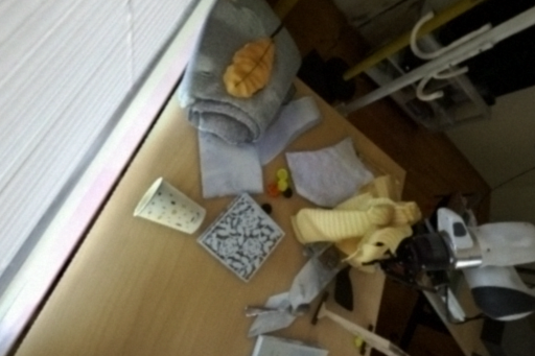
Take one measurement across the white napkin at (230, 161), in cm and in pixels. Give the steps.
Real size ≈ 15.4 cm
Opposite edges: (200, 164), (260, 159)
Apparent size = √((260 - 200)² + (164 - 159)²) = 60 px
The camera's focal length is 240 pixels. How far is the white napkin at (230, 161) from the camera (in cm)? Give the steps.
Depth = focal length × real size / apparent size = 240 × 15.4 / 60 = 61.6 cm
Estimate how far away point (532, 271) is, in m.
1.351
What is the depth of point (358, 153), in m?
0.877
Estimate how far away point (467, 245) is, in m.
0.470
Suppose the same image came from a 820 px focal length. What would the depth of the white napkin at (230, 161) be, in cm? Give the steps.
Depth = focal length × real size / apparent size = 820 × 15.4 / 60 = 210.5 cm
